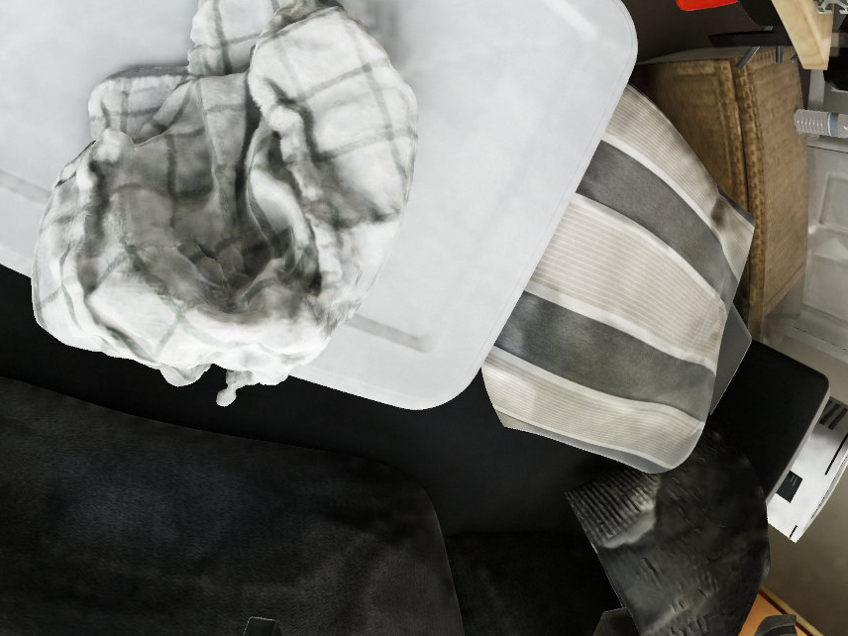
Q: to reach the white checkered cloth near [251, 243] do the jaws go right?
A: no
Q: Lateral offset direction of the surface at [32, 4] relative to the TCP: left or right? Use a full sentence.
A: In this image, the surface at [32, 4] sits on the gripper's left.
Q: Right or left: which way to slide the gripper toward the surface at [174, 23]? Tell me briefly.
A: The surface at [174, 23] is positioned to the gripper's left.
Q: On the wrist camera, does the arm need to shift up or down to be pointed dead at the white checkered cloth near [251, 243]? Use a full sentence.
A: From the wrist cam's viewpoint, getting the tool on the white checkered cloth near [251, 243] means going up.
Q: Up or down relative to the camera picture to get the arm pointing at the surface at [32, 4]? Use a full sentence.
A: As shown by the wrist cam, the gripper reaches the surface at [32, 4] in aim by moving up.
